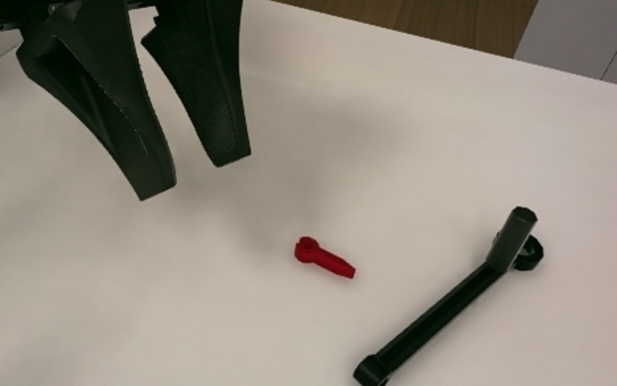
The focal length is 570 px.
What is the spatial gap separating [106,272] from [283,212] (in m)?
0.109

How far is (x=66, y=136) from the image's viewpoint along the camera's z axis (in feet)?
1.190

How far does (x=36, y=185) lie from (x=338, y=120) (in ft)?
0.706

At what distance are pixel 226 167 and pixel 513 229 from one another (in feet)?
0.564

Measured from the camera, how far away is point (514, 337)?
0.310 m

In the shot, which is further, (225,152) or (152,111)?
(225,152)

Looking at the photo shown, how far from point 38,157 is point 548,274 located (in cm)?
31.4

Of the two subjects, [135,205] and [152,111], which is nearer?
[152,111]

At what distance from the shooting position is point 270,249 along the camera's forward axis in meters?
0.324

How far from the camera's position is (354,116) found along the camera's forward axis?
1.413 feet

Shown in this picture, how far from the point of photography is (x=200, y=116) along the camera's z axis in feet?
0.779

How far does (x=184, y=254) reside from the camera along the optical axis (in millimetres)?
310

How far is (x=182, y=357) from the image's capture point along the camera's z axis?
0.878ft

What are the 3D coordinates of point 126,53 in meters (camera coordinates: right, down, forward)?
(-0.063, -0.048, 0.188)

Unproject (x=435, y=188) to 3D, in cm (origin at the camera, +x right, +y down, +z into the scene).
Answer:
(8.2, -0.4, 38.5)

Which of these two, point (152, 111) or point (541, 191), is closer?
point (152, 111)

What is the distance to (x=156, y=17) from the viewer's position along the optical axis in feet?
0.765

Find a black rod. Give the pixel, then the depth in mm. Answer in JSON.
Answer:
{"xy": [366, 372], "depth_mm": 265}

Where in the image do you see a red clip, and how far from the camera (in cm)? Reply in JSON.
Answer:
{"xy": [304, 251], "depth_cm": 31.5}
